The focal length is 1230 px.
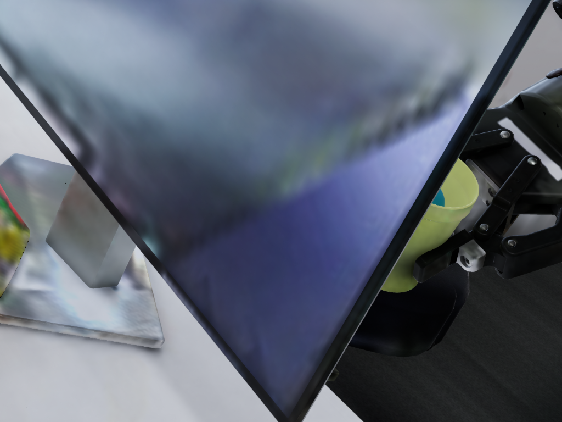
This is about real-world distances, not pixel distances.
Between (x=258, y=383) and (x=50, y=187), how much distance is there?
0.376 metres

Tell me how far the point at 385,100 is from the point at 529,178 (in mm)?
169

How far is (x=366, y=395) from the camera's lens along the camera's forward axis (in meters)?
2.366

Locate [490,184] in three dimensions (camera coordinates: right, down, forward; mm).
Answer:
(127, -16, 749)

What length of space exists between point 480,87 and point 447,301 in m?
1.169

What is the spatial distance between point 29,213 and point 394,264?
1.326ft

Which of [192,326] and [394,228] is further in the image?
[192,326]

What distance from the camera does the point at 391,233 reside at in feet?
1.980

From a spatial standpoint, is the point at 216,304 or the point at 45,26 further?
the point at 45,26

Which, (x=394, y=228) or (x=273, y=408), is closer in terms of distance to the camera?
(x=394, y=228)

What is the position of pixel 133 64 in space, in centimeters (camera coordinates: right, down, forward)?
(-8.9, -8.9, 74.6)

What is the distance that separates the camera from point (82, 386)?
78.7 centimetres

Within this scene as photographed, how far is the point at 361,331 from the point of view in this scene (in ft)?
5.596

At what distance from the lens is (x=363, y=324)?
170.1 centimetres

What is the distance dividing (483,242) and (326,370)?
15.0 cm

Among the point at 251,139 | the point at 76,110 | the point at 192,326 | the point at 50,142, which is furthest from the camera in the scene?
the point at 50,142

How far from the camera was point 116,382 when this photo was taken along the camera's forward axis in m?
0.806

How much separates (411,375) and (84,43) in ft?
6.015

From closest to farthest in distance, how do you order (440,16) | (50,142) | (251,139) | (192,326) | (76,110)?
(440,16) < (251,139) < (76,110) < (192,326) < (50,142)

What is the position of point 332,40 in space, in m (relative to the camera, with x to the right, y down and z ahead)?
(0.027, -0.088, 0.634)

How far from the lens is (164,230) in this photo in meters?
0.721

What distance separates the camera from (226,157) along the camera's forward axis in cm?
68.6

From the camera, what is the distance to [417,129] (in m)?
0.594
